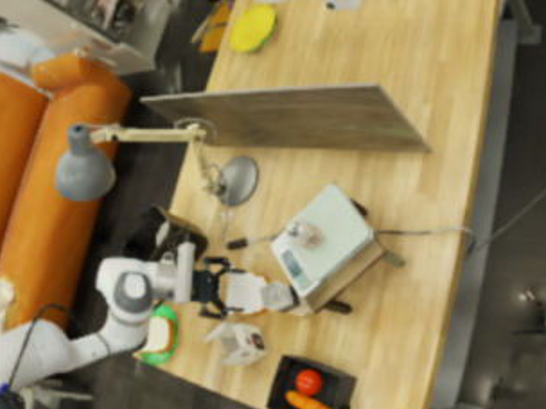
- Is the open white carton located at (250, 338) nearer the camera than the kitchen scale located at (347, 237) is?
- no
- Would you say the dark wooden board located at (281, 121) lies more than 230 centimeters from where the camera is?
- no
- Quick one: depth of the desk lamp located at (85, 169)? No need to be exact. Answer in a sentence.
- The camera is 125 centimeters from the desk lamp located at (85, 169).
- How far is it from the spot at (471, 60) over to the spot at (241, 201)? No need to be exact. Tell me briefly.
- About 70 centimeters, straight-line.
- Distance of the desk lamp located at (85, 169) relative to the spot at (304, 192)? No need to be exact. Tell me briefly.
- Close to 54 centimeters.
